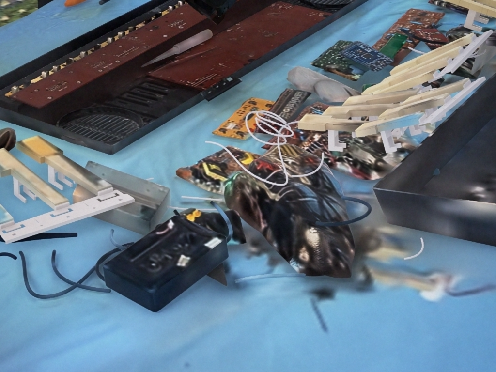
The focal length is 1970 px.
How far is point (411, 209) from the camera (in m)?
2.10
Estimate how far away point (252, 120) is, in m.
2.37
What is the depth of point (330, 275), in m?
2.01
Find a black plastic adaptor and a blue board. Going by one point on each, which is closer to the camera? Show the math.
Black plastic adaptor: at (168, 268), depth: about 197.9 cm
Blue board: at (371, 57), depth: about 248.6 cm
Compare the depths: 197.9 < 248.6
Closer: black plastic adaptor
